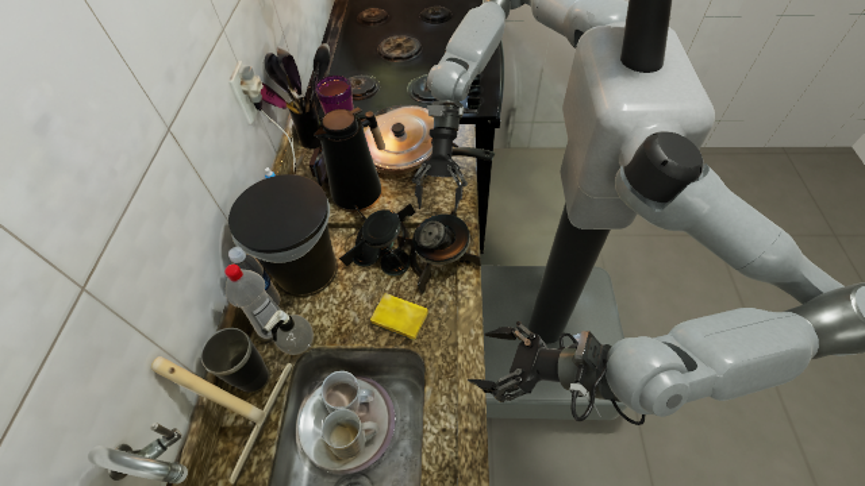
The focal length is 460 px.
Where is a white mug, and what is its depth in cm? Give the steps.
Pixel: (334, 396)
Endpoints: (321, 392), (374, 392)
Span in pixels = 374 − 321 = 53 px
Actual span ≈ 12.5 cm
Distance = focal length × actual span ÷ span in pixels = 460 × 12.5 ÷ 53 = 108.5 cm
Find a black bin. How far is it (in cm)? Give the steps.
Pixel: (264, 227)
Endpoints: (229, 230), (326, 198)
Span in pixels = √((326 − 229)² + (230 − 198)²) = 102 px
Actual span ≈ 21.1 cm
Distance = focal length × actual span ÷ span in pixels = 460 × 21.1 ÷ 102 = 95.2 cm
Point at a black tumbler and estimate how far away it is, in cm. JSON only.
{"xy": [225, 359], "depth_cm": 97.1}
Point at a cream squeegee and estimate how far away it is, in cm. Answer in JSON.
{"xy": [211, 392], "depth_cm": 85.8}
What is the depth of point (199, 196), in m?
0.94
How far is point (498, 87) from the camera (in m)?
1.60
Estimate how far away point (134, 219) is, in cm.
74.9
